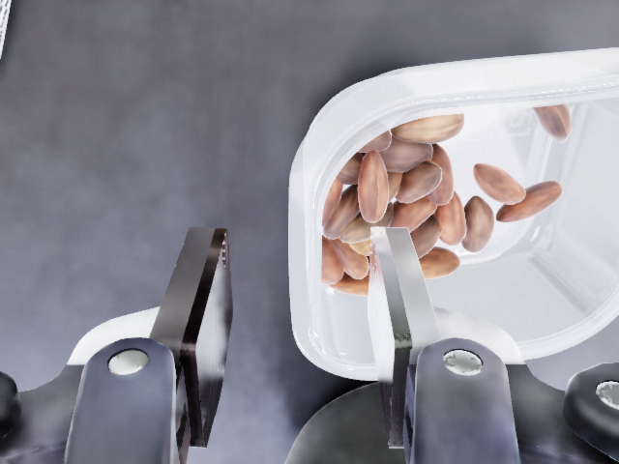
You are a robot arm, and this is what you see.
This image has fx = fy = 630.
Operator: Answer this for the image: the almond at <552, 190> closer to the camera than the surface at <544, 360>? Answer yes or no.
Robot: Yes
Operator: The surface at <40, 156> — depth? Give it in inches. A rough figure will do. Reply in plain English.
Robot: The depth of the surface at <40, 156> is 6 in.
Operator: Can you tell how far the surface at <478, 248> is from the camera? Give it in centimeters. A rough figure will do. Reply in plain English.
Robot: The depth of the surface at <478, 248> is 18 cm.
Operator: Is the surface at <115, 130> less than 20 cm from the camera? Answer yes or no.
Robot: Yes
